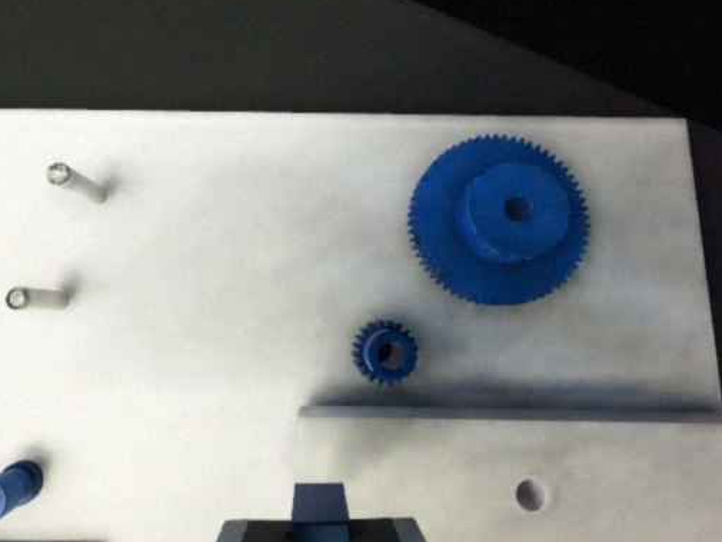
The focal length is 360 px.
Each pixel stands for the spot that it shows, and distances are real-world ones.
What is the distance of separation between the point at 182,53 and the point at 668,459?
9.09 inches

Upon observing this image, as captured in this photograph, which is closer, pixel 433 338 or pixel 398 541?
pixel 398 541

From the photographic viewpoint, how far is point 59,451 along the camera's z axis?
0.11 metres

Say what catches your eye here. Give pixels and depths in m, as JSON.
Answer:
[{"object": "small blue gear", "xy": [405, 348], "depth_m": 0.113}, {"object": "large blue gear", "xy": [526, 209], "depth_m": 0.127}]

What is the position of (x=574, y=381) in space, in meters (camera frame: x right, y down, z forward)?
(0.074, 0.039, 0.141)

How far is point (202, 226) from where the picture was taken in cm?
12.9

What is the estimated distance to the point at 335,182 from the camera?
0.454 feet

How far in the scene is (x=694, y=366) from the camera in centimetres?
14.7

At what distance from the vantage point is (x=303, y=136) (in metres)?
0.14

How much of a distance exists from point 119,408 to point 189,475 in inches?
1.36

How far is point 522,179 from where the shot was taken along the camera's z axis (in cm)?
12.5

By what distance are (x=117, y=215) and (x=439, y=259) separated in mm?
121

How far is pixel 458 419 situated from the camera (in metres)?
0.12

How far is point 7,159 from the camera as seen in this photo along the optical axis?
0.12 metres

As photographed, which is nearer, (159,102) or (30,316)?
(30,316)

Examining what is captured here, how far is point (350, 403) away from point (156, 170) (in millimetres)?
115

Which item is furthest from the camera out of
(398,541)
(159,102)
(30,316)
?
(159,102)

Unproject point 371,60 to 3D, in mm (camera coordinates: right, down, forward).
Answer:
(2, -90, 154)
